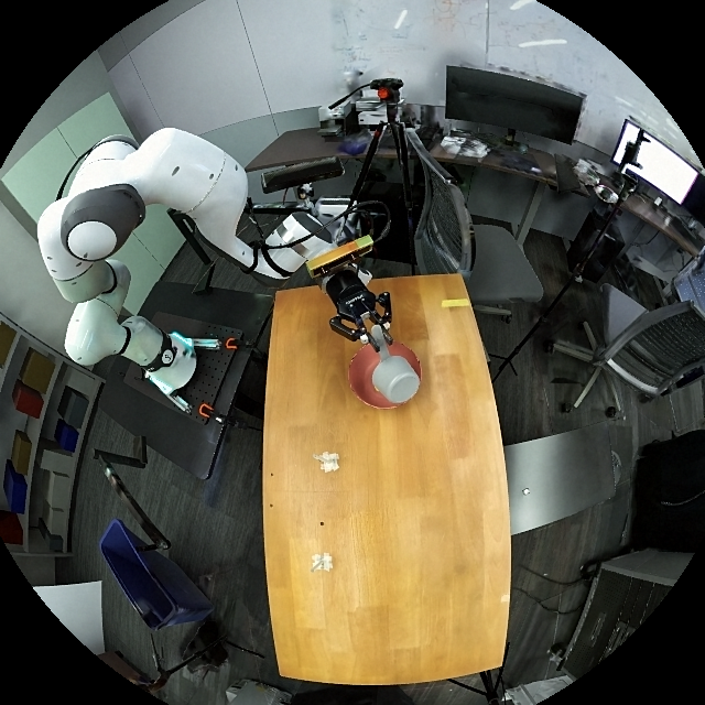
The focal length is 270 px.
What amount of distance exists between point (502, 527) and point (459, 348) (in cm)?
47.6

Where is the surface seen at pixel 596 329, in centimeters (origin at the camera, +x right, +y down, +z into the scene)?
(174.6, -16.2, 140.5)

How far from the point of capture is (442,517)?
1.716 feet

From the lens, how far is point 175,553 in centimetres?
112.2

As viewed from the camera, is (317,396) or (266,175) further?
(317,396)

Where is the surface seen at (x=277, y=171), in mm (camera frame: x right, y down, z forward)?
(-150, -359, 446)

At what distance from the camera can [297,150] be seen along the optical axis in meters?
1.376

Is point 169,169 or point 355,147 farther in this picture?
point 355,147

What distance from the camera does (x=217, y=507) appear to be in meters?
1.253

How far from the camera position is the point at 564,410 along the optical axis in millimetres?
1203

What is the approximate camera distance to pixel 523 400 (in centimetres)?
130.9

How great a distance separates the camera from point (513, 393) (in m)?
1.334

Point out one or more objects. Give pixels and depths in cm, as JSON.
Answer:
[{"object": "grey measuring cup", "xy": [398, 386], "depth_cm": 50.6}, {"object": "blue bin", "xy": [150, 572], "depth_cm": 60.5}]

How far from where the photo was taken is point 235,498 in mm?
1271

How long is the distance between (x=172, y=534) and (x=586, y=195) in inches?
127.60

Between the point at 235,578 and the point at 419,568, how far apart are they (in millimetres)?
1256

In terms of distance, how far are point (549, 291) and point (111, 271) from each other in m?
2.265

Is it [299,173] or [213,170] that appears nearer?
[213,170]
